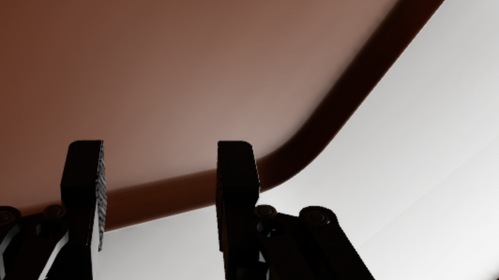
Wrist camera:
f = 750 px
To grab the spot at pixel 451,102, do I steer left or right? right
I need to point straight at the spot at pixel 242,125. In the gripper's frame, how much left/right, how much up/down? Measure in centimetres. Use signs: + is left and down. (-3.7, 8.5)
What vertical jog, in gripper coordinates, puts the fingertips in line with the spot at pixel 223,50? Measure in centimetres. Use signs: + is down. 2.8
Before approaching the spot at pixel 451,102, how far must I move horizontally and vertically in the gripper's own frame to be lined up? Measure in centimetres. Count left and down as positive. (-19.9, 15.5)
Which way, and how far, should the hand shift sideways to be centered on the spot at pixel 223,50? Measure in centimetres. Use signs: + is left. -2.4
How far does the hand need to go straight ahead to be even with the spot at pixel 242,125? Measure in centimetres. 16.7
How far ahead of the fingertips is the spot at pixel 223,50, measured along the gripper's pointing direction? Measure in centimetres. 13.0
